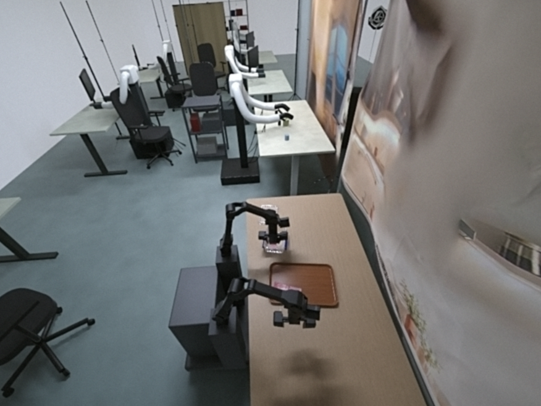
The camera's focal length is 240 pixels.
the depth at pixel column 209, row 210?
(a) 3.03m
(b) 5.11m
=> a
Depth to the brown wooden tray at column 323, row 282, please.
(a) 6.54m
(b) 1.42m
(c) 0.66m
(d) 3.05m
=> b
i need the depth for pixel column 355, row 48
(a) 1.10m
(b) 2.17m
(c) 4.28m
=> b
Estimate the distance from the camera to pixel column 339, row 191.
(a) 3.51m
(b) 2.20m
=> b
